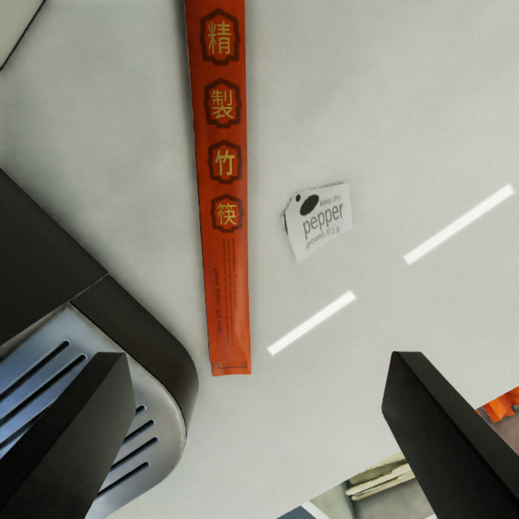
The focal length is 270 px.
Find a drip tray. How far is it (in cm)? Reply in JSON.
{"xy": [99, 310], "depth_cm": 14.0}
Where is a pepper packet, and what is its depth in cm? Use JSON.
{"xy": [330, 215], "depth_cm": 15.5}
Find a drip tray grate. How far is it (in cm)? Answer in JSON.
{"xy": [156, 465], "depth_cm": 16.0}
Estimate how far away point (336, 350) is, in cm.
18.6
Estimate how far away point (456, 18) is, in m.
0.129
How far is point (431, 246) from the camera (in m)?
0.164
